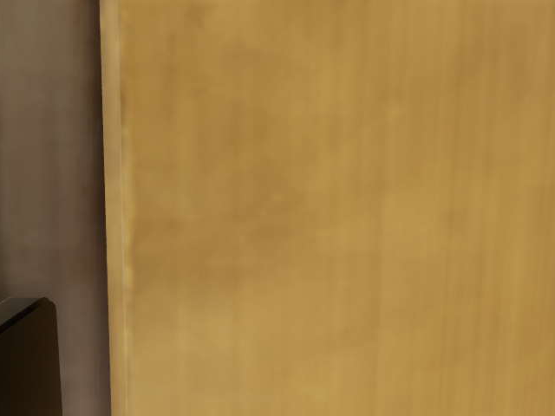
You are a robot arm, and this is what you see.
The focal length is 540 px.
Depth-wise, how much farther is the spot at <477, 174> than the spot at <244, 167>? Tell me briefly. 3.5 centimetres behind.
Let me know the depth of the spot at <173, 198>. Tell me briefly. I'd say 10.6 centimetres.
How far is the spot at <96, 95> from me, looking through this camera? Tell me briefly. About 12.2 centimetres.
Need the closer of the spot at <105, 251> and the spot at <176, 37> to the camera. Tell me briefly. The spot at <176, 37>, I think.
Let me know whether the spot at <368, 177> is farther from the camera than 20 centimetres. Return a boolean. false
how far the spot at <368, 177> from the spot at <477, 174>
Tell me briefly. Roughly 3.8 centimetres.
